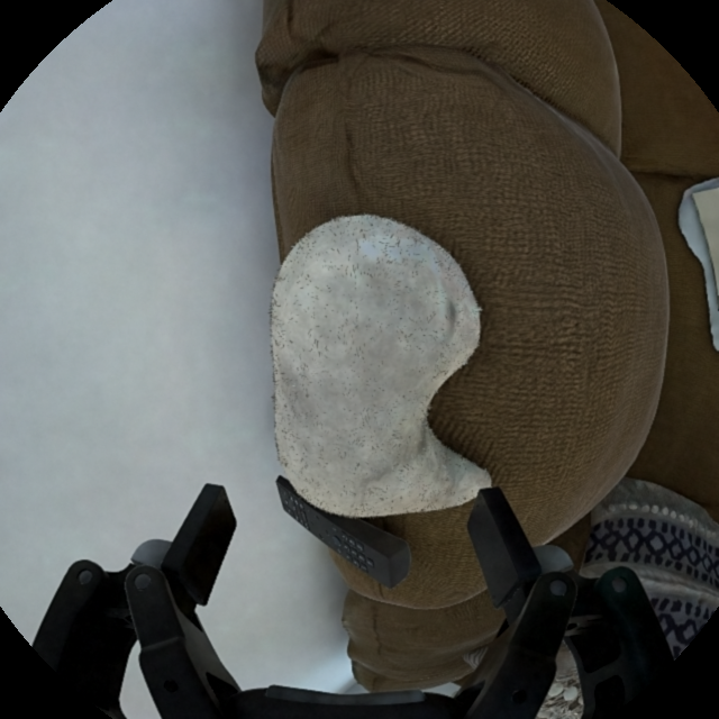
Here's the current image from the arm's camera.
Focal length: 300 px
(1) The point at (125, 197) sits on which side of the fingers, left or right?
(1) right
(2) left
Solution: (2) left
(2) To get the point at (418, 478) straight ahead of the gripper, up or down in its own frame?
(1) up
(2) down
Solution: (2) down
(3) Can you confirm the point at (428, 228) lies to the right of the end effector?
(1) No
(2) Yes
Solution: (2) Yes
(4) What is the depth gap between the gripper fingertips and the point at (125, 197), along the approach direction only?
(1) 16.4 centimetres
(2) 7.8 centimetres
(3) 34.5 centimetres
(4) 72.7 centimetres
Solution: (1) 16.4 centimetres
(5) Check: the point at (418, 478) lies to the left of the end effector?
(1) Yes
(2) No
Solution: (2) No
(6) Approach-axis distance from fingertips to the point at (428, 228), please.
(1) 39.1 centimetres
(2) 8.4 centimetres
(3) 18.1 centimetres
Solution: (2) 8.4 centimetres
